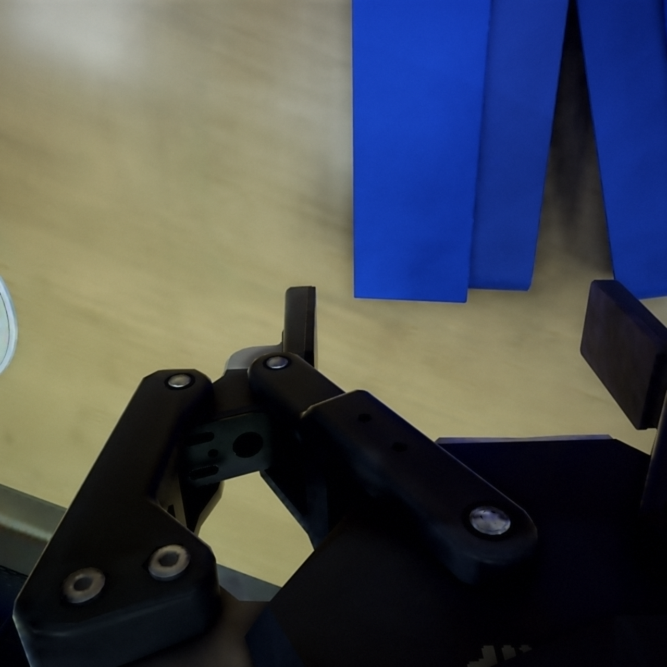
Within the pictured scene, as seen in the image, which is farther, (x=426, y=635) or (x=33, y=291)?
(x=33, y=291)

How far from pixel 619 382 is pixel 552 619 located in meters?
0.090

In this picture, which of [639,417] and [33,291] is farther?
[33,291]

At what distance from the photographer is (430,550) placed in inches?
3.19

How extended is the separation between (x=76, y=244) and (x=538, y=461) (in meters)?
0.221

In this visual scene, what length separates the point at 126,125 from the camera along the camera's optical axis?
235 mm

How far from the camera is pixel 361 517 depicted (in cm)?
8.9

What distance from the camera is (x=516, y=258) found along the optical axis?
0.666 feet

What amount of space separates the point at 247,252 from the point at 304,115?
5.8cm

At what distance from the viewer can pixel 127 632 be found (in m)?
0.074

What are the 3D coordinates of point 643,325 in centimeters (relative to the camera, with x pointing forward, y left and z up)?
(13.9, -6.8, 0.2)

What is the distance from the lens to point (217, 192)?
0.790 feet

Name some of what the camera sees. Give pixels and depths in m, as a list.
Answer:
- blue building block (429, 63): 0.180 m

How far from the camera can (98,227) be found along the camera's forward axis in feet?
0.839

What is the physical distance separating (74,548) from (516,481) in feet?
0.205

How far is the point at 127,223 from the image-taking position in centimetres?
25.3

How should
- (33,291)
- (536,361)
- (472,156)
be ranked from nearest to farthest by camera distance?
(472,156)
(536,361)
(33,291)

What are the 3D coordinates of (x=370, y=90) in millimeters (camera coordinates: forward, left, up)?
(186, -11, 72)
